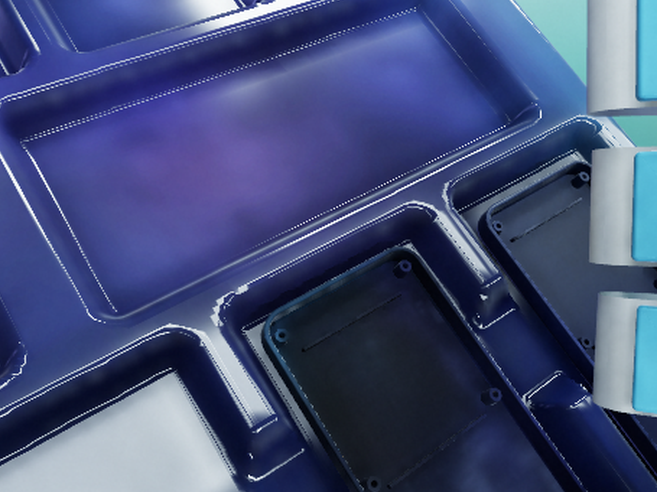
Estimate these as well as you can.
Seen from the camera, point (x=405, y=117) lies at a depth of 21.7 centimetres.
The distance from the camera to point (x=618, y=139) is 22.3 centimetres.
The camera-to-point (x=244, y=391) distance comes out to 15.3 centimetres.
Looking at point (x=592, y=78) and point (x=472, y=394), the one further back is point (x=472, y=394).
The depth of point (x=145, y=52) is 18.7 centimetres.
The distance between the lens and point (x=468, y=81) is 23.2 centimetres.
